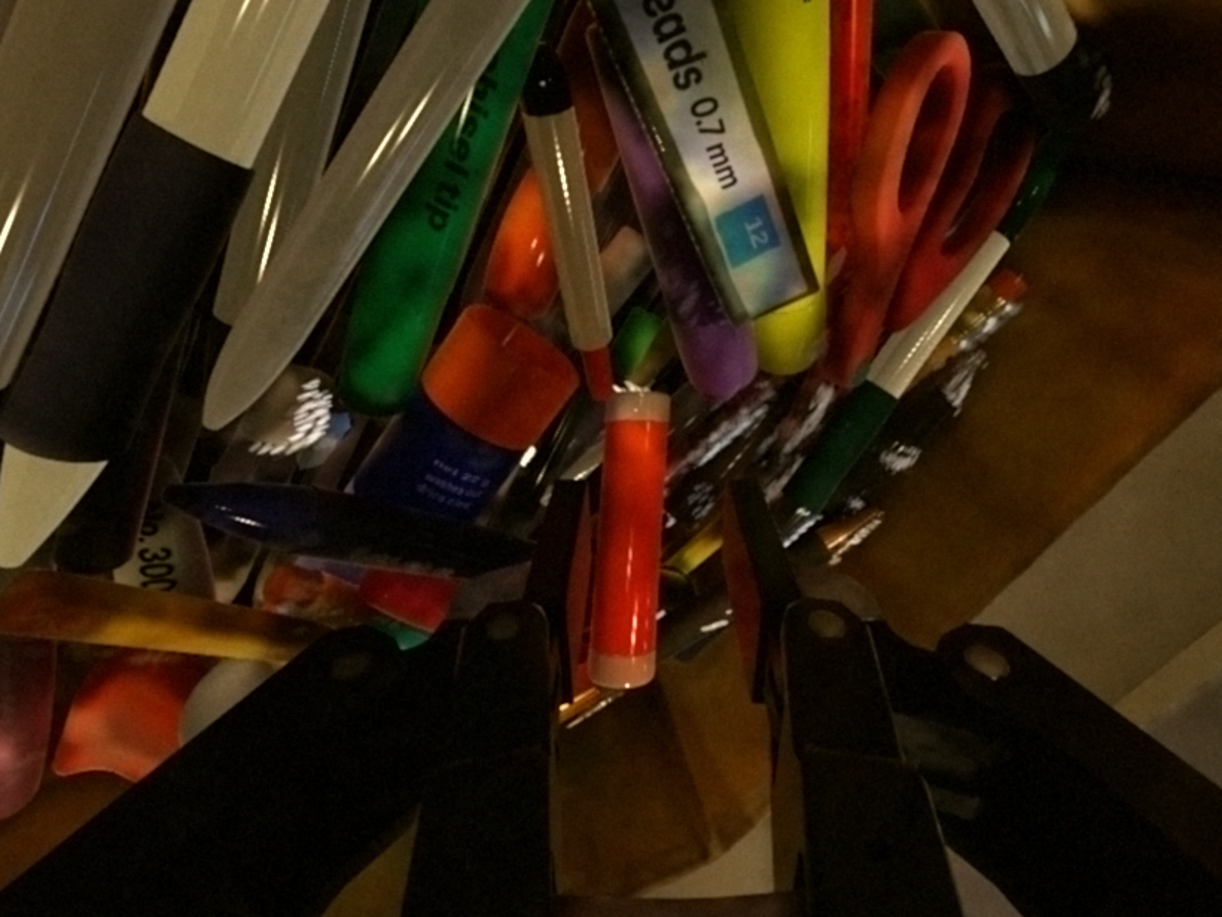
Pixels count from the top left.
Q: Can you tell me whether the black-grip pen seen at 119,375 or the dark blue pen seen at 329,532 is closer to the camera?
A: the black-grip pen
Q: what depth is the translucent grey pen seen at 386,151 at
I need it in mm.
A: 69 mm
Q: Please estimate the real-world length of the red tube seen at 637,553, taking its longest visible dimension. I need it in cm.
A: 4.8 cm
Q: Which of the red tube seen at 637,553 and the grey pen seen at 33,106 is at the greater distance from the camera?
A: the red tube
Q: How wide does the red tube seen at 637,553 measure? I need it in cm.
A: 1.5 cm
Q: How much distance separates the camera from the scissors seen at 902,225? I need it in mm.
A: 111 mm
